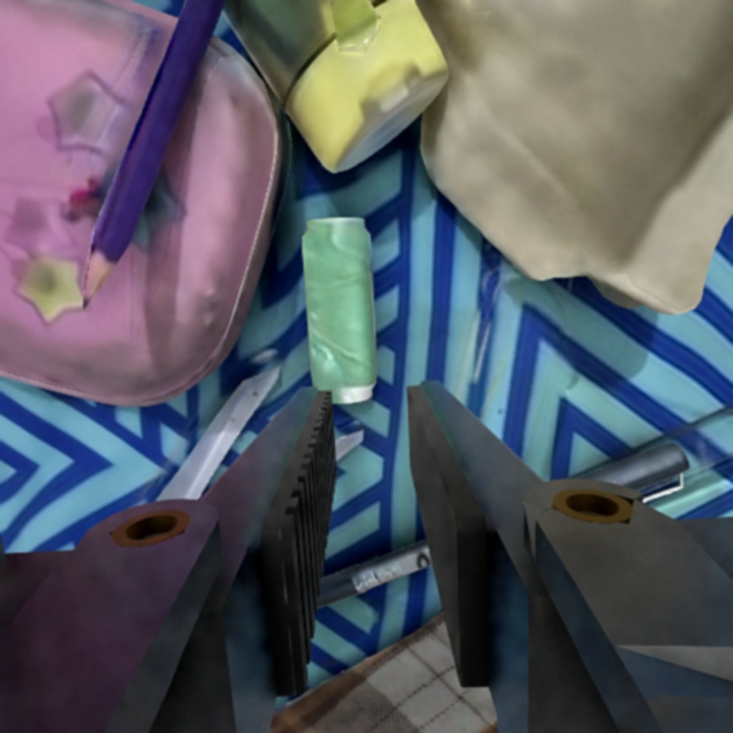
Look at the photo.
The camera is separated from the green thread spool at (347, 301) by 0.148 m.
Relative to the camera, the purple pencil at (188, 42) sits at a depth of 0.110 m.
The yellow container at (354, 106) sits 0.118 m from the camera.
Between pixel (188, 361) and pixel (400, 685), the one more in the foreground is pixel (188, 361).
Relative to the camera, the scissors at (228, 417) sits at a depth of 0.174 m.
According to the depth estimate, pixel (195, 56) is 0.112 m from the camera.
